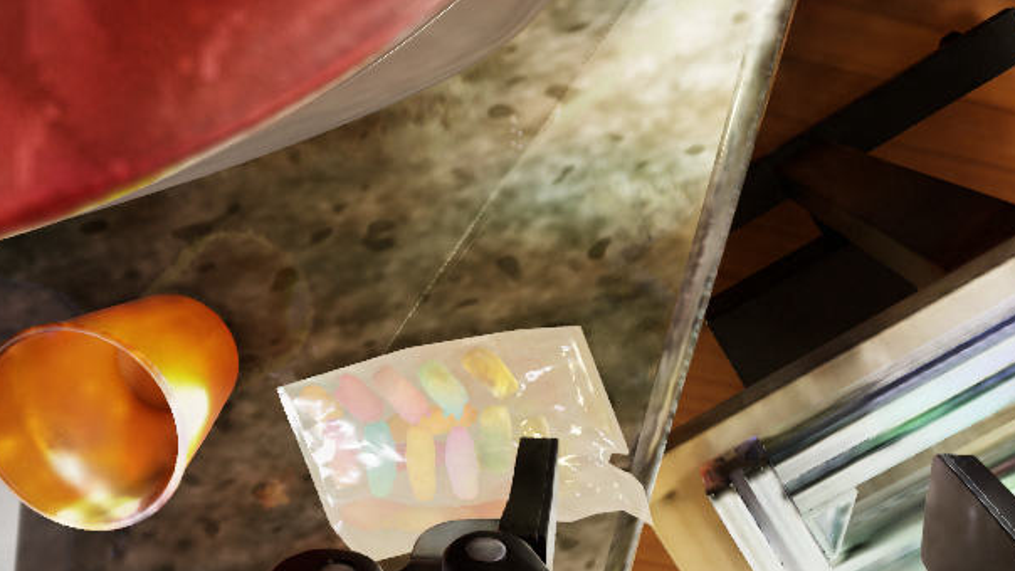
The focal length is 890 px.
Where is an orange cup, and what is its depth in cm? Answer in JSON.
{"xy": [103, 454], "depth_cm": 37.3}
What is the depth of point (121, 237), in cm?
39.4
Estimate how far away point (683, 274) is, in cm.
40.1
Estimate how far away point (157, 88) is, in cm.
12.4
